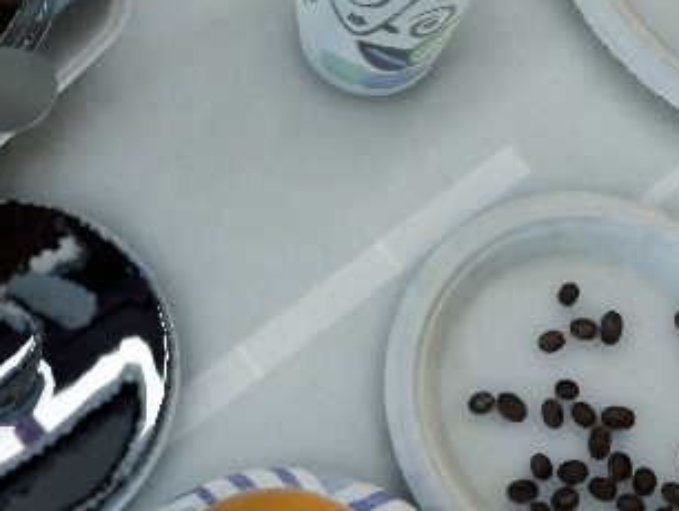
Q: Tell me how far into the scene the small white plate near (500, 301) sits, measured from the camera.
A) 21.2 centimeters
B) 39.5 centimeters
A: B
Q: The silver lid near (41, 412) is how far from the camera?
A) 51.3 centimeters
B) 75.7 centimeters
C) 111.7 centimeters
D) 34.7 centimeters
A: D
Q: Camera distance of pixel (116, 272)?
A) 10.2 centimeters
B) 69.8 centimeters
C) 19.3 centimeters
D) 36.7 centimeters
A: D
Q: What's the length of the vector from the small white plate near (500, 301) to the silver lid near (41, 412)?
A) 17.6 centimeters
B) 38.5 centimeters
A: A
